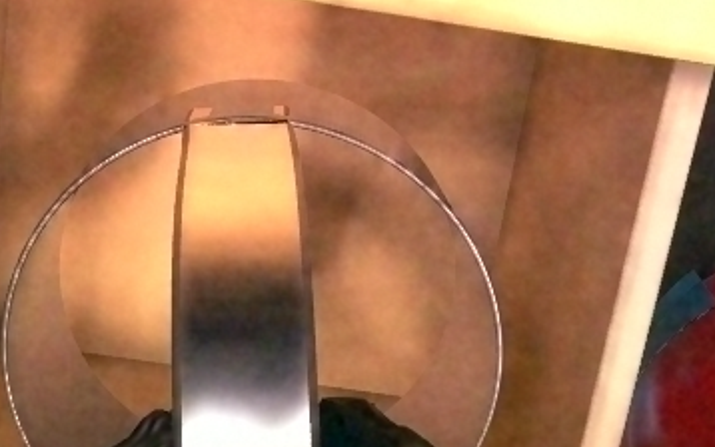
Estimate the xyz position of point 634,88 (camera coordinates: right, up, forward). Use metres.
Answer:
(0.039, 0.019, 0.178)

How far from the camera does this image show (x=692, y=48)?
5.93 inches

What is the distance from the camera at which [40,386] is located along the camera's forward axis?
0.484ft

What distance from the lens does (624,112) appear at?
0.181 meters

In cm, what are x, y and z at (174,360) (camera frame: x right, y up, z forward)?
(-1.5, -1.1, 9.8)

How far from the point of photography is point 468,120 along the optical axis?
0.248 metres

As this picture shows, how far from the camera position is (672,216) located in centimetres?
16.8

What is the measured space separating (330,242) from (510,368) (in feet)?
0.158

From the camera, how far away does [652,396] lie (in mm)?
236

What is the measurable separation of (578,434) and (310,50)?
100 millimetres

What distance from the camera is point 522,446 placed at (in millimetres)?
208

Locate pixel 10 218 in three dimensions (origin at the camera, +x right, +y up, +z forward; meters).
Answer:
(-0.070, 0.001, 0.247)

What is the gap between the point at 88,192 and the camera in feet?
0.809

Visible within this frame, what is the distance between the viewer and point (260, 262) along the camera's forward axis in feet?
0.337
